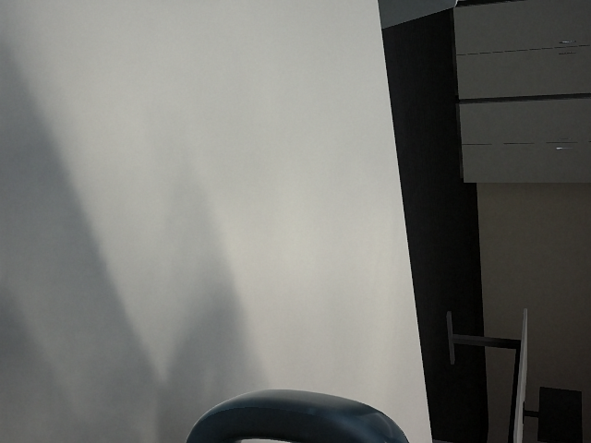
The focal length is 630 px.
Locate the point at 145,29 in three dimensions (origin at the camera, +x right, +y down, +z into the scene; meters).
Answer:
(-0.048, -0.061, 0.202)

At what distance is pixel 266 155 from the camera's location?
287 millimetres

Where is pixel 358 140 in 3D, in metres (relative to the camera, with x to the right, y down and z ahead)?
(0.042, -0.054, 0.420)

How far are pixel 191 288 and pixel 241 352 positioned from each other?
5.2 centimetres

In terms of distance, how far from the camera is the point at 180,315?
225 millimetres

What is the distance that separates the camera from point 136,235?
20.0cm

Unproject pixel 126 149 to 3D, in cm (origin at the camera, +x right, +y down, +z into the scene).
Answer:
(-5.2, -2.2, 19.4)

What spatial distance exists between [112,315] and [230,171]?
0.087 m

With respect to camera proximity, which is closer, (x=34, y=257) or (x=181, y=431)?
(x=34, y=257)

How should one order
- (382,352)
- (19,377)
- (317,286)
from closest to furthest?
1. (19,377)
2. (317,286)
3. (382,352)

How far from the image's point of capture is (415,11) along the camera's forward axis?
64.85 inches

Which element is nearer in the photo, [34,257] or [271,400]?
[34,257]

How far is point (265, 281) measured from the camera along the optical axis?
29.0 cm

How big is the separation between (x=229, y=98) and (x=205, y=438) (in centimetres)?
13.1

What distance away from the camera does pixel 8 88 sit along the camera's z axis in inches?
5.99

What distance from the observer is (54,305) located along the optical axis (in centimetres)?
16.8

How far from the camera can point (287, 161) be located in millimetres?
310

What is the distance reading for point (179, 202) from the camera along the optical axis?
0.729 feet

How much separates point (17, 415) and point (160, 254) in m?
0.071

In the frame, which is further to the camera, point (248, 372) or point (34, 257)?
point (248, 372)

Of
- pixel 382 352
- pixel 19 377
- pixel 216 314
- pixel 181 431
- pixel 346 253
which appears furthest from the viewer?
pixel 382 352

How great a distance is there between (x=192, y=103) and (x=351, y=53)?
7.78 inches

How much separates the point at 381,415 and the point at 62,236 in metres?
0.107
